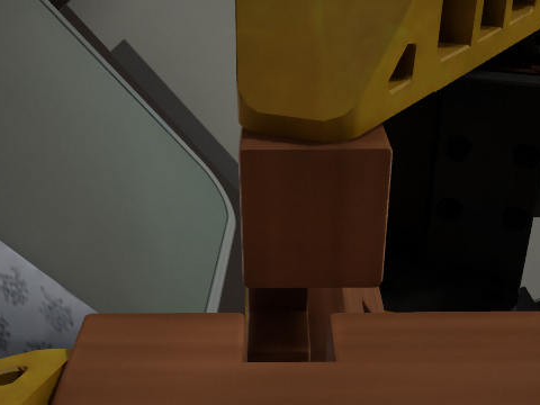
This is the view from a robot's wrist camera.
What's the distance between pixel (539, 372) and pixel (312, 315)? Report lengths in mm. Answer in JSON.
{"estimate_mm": 38}
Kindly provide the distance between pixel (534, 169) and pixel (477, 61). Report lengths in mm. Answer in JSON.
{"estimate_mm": 59}
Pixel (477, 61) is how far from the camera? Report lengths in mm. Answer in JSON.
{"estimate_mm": 104}
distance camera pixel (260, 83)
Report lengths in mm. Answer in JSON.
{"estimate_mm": 86}
